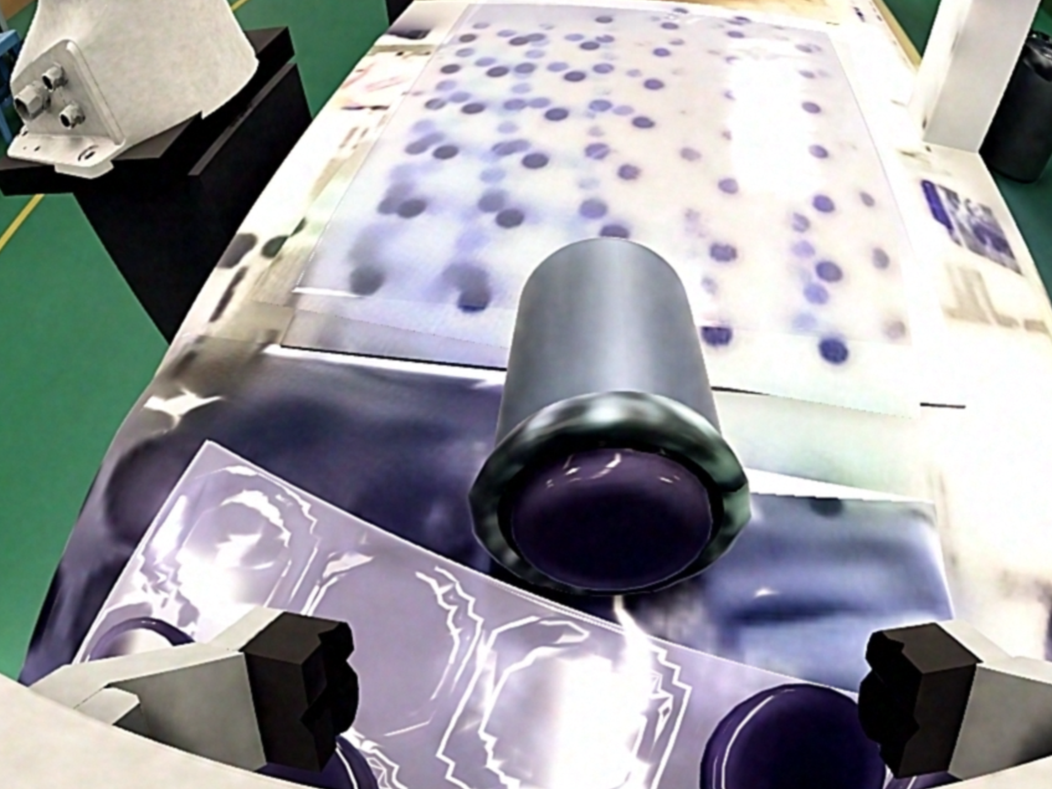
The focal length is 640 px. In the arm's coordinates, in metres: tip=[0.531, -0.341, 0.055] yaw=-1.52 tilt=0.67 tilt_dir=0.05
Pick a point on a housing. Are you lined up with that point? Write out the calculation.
Housing: pixel (629, 354)
Going straight down, the gripper lands at: (601, 718)
Gap right in the image ≈ 0.004 m
Gap up in the image ≈ 0.078 m
Image right, in the arm's axes = (cos(yaw), sin(yaw)) = (cos(-1.52), sin(-1.52)) = (0.051, -0.999)
Image up, in the arm's axes = (-sin(yaw), cos(yaw)) = (0.999, 0.051)
Move = gap right × image right + gap up × image up = 0.004 × (0.051, -0.999) + 0.078 × (0.999, 0.051) = (0.078, 0.000) m
Target = tip + move = (0.531, -0.341) + (0.078, 0.000) = (0.609, -0.341) m
Length of the move = √(0.078² + 0.000²) = 0.078 m
Lined up (within 0.02 m)? 0.078 ≥ 0.02, so no
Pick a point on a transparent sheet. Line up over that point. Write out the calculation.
Transparent sheet: pixel (338, 342)
Going straight down, the gripper lands at: (601, 718)
Gap right in the image ≈ -0.109 m
Gap up in the image ≈ 0.136 m
Image right, in the arm's axes = (cos(yaw), sin(yaw)) = (cos(-1.52), sin(-1.52)) = (0.051, -0.999)
Image up, in the arm's axes = (-sin(yaw), cos(yaw)) = (0.999, 0.051)
Move = gap right × image right + gap up × image up = -0.109 × (0.051, -0.999) + 0.136 × (0.999, 0.051) = (0.130, 0.116) m
Target = tip + move = (0.531, -0.341) + (0.130, 0.116) = (0.661, -0.225) m
Length of the move = √(0.130² + 0.116²) = 0.174 m
Lined up before moving (within 0.02 m)? 0.174 ≥ 0.02, so no
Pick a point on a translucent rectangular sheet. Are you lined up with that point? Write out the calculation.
Translucent rectangular sheet: pixel (768, 201)
Going straight down, the gripper lands at: (601, 718)
Gap right in the image ≈ 0.077 m
Gap up in the image ≈ 0.227 m
Image right, in the arm's axes = (cos(yaw), sin(yaw)) = (cos(-1.52), sin(-1.52)) = (0.051, -0.999)
Image up, in the arm's axes = (-sin(yaw), cos(yaw)) = (0.999, 0.051)
Move = gap right × image right + gap up × image up = 0.077 × (0.051, -0.999) + 0.227 × (0.999, 0.051) = (0.231, -0.065) m
Target = tip + move = (0.531, -0.341) + (0.231, -0.065) = (0.762, -0.406) m
Length of the move = √(0.231² + (-0.065)²) = 0.240 m
Lined up (within 0.02 m)? 0.240 ≥ 0.02, so no
